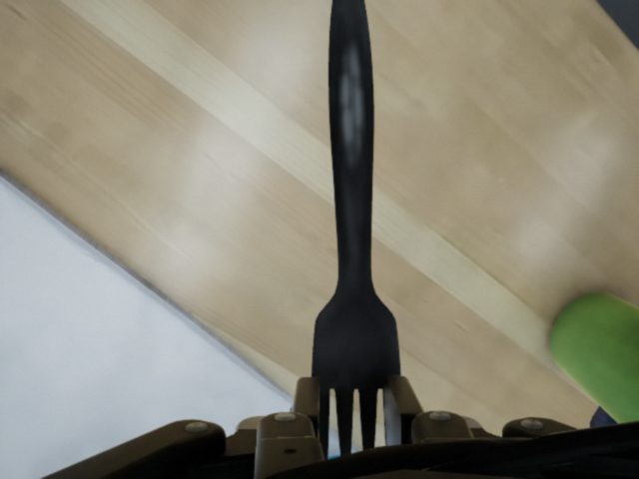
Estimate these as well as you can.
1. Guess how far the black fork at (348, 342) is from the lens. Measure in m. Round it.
Close to 0.20 meters.
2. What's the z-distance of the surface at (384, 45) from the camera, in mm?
I'd estimate 396 millimeters.
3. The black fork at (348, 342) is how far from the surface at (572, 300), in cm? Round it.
approx 34 centimeters
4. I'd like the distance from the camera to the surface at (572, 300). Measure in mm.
Estimated at 492 millimeters.
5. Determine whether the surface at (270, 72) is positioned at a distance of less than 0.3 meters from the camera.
no
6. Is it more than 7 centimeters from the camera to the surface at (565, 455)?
yes
